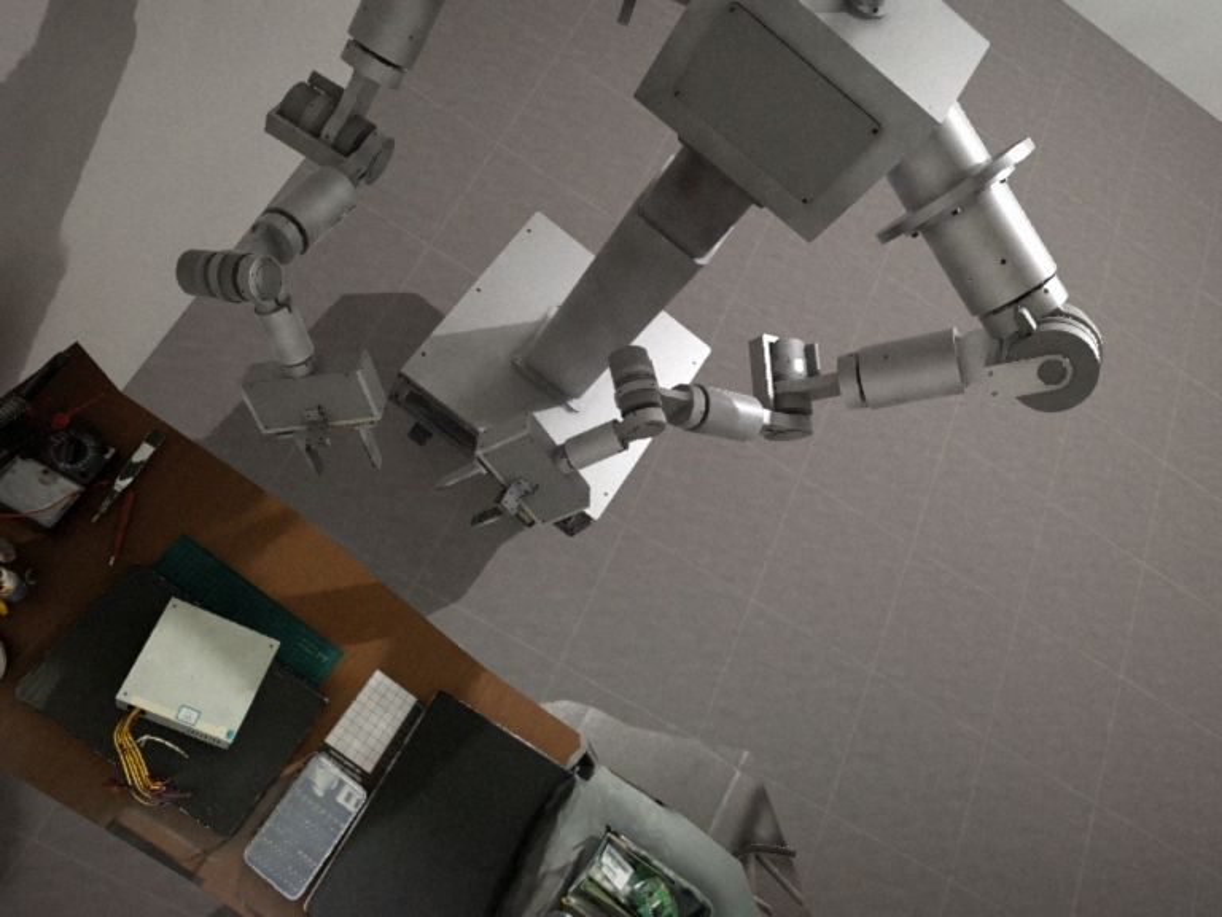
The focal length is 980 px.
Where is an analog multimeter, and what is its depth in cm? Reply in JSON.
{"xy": [42, 472], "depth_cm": 140.8}
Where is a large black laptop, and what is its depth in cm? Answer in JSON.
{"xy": [470, 817], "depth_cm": 146.4}
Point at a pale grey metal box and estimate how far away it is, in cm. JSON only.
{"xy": [201, 680], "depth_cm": 132.2}
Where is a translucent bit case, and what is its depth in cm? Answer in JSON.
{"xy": [331, 792], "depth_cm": 140.0}
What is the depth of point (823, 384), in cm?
148.6
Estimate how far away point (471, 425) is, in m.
2.045
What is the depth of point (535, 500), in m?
1.382
